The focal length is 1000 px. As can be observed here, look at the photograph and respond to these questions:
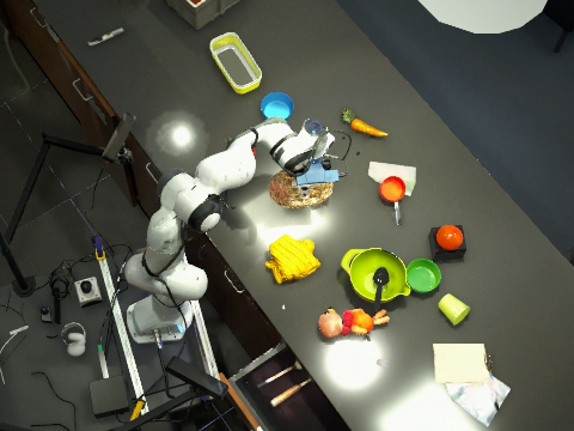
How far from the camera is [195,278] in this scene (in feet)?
9.887

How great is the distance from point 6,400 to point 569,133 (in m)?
2.858

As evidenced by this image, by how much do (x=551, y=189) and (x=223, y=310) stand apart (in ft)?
5.373

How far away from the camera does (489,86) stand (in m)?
4.813

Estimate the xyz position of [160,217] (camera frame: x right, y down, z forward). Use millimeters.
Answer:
(-358, 5, 2827)

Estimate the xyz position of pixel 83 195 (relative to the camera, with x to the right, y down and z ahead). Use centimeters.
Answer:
(-92.1, -8.9, 449.4)

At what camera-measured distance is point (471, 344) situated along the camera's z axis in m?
3.304

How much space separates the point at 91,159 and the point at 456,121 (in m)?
1.712

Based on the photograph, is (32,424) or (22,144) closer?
(32,424)

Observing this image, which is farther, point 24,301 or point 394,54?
point 394,54

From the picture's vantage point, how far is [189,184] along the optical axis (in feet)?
9.259

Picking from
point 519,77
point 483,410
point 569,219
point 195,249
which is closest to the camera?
point 483,410

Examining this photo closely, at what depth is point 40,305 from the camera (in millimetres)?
3399

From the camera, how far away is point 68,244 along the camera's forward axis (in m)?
4.390

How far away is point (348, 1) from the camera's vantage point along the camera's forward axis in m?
4.996

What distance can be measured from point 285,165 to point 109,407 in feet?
3.176

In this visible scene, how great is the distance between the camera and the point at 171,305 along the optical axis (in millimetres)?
3128
